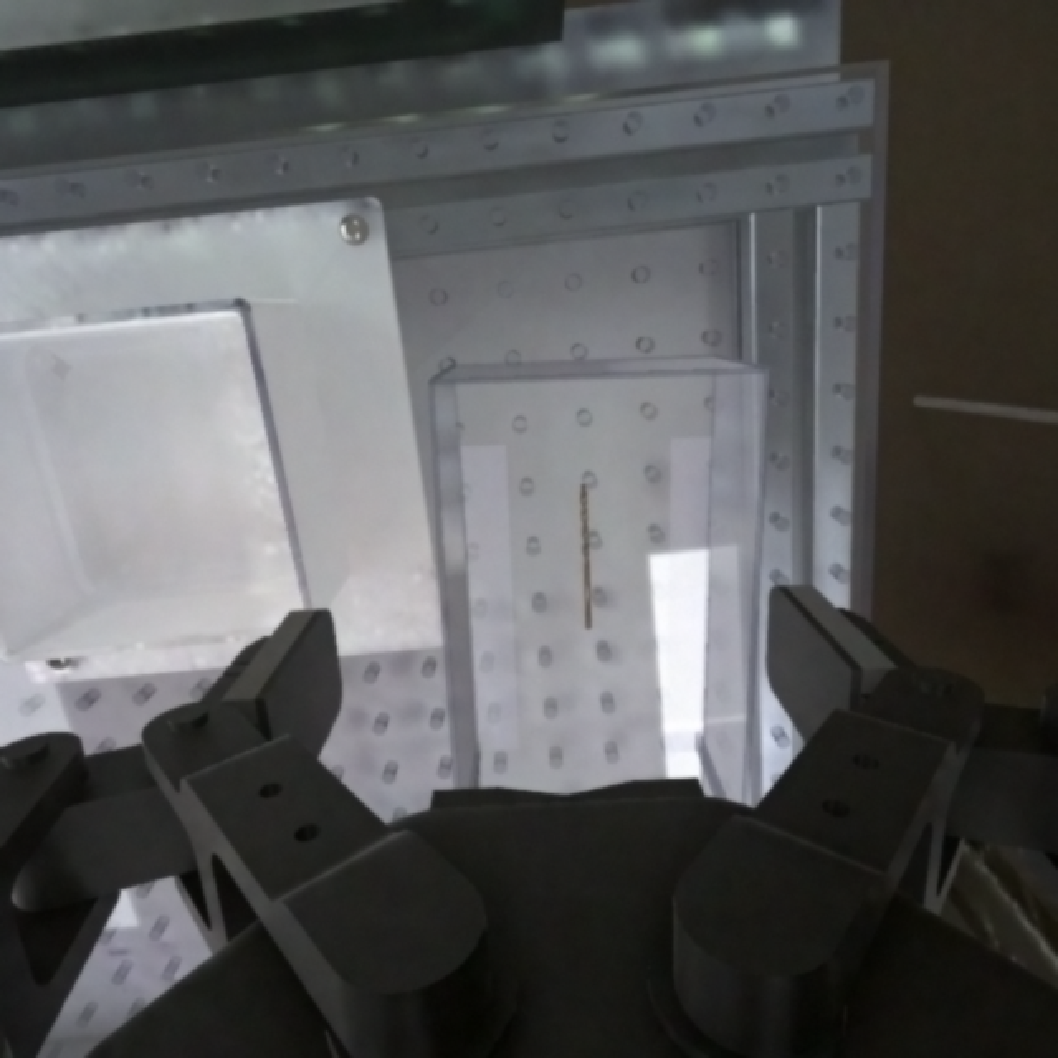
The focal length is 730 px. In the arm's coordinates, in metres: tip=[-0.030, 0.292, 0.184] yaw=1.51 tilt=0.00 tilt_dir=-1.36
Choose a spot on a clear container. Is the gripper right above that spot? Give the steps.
Clear container: pixel (667, 543)
Going straight down, the gripper lands at: (540, 478)
Offset right in the picture ≈ 0.049 m
Offset up in the picture ≈ -0.029 m
Picture right, in the arm's axes = (cos(yaw), sin(yaw)) = (cos(1.51), sin(1.51)) = (0.061, 0.998)
Picture up, in the arm's axes = (-sin(yaw), cos(yaw)) = (-0.998, 0.061)
Move = offset right × picture right + offset up × picture up = 0.049 × (0.061, 0.998) + (-0.029) × (-0.998, 0.061) = (0.032, 0.047) m
Goal = tip + move = (-0.030, 0.292) + (0.032, 0.047) = (0.002, 0.339) m
Distance to move = √(0.032² + 0.047²) = 0.057 m
Lined up (within 0.02 m)? 0.057 ≥ 0.02, so no
